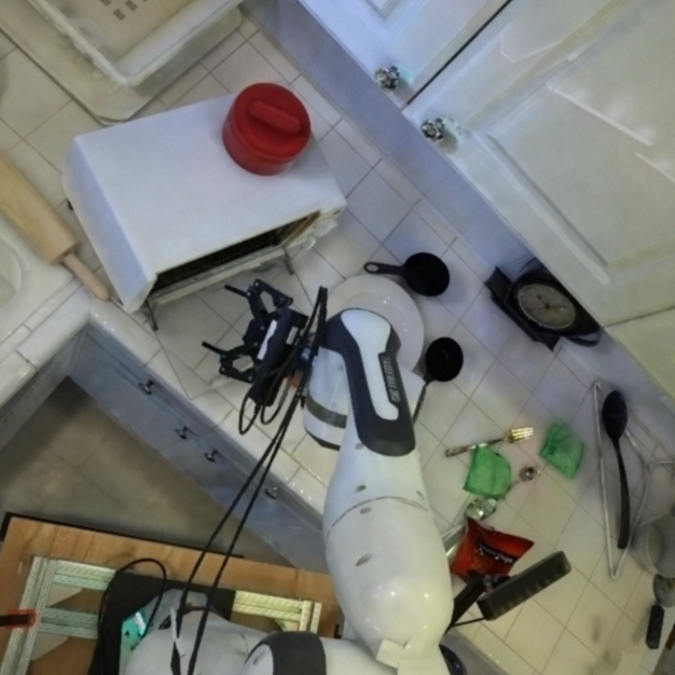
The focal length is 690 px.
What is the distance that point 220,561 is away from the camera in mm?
1234

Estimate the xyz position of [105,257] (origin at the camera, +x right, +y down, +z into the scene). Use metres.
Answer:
(-0.352, -0.121, 1.053)

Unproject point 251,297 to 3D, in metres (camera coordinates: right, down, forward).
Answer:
(-0.126, -0.059, 1.019)

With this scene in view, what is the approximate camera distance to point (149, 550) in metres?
1.189

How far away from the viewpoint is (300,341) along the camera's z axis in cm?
90.6

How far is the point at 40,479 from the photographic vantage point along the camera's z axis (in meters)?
1.859

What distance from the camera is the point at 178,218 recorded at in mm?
989

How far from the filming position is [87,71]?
118.5cm

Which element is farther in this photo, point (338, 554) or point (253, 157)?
point (253, 157)

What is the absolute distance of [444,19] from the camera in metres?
0.704

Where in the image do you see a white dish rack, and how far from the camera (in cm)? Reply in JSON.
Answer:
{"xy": [135, 39], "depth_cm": 121.6}

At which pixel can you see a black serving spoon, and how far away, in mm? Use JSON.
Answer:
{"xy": [616, 425], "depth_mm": 1496}

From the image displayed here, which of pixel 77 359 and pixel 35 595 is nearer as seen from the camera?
pixel 35 595

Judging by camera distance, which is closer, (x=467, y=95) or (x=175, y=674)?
(x=175, y=674)

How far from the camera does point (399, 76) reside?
2.605ft

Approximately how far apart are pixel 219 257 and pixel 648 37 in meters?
0.764

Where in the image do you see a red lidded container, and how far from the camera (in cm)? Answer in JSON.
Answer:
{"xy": [266, 120], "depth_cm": 99.5}

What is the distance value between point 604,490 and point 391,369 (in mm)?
909

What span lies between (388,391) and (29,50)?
874 millimetres

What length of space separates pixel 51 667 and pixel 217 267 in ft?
2.301

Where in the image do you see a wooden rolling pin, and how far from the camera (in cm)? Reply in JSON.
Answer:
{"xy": [19, 193], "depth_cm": 104.9}
